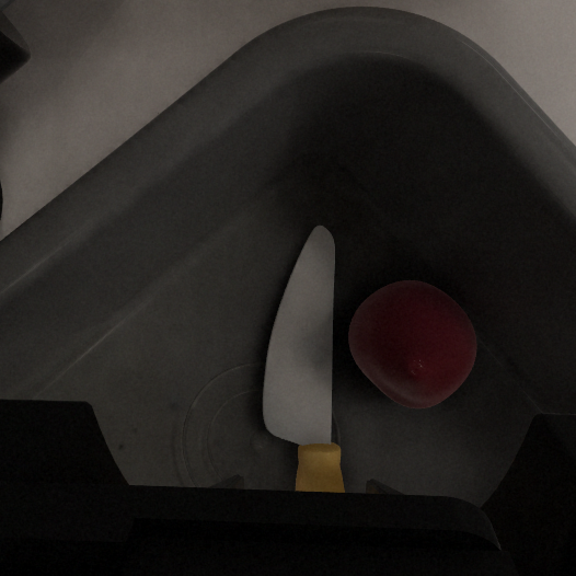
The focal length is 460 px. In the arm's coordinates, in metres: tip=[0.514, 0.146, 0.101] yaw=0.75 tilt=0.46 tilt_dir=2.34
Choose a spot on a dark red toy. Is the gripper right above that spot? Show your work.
Dark red toy: pixel (388, 340)
Spot straight below the gripper: (304, 481)
Gap right in the picture: about 0.024 m
Gap up in the picture: about 0.050 m
Picture right, in the arm's axes = (cos(yaw), sin(yaw)) = (cos(0.75), sin(0.75)) = (0.732, 0.682)
Picture up, in the arm's axes = (-sin(yaw), cos(yaw)) = (-0.682, 0.732)
Move = gap right * picture right + gap up * picture up = 0.024 * (0.732, 0.682) + 0.050 * (-0.682, 0.732) = (-0.017, 0.053) m
Target = tip + move = (0.514, 0.146) + (-0.017, 0.053) = (0.497, 0.199) m
Length of the move = sqrt((-0.017)^2 + 0.053^2) = 0.056 m
Lined up (within 0.02 m)? 0.056 >= 0.02, so no
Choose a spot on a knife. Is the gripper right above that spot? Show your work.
Knife: pixel (304, 294)
Spot straight below the gripper: (304, 481)
Gap right in the picture: about -0.001 m
Gap up in the picture: about 0.062 m
Picture right, in the arm's axes = (cos(yaw), sin(yaw)) = (cos(0.75), sin(0.75)) = (0.732, 0.682)
Picture up, in the arm's axes = (-sin(yaw), cos(yaw)) = (-0.682, 0.732)
Move = gap right * picture right + gap up * picture up = -0.001 * (0.732, 0.682) + 0.062 * (-0.682, 0.732) = (-0.043, 0.045) m
Target = tip + move = (0.514, 0.146) + (-0.043, 0.045) = (0.471, 0.191) m
Length of the move = sqrt((-0.043)^2 + 0.045^2) = 0.062 m
Lined up (within 0.02 m)? 0.062 >= 0.02, so no
